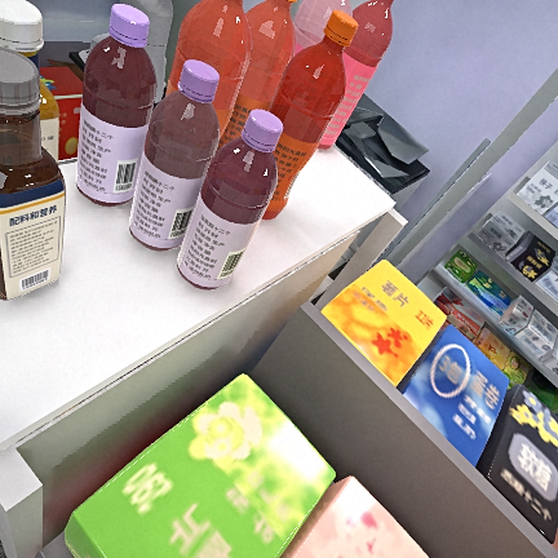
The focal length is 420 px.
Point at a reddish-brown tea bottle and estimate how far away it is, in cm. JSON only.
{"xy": [10, 211], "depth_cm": 29.3}
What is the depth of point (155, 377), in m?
0.456
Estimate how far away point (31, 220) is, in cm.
31.3
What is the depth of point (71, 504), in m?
0.614
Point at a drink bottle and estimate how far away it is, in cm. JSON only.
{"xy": [233, 193], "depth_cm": 36.5}
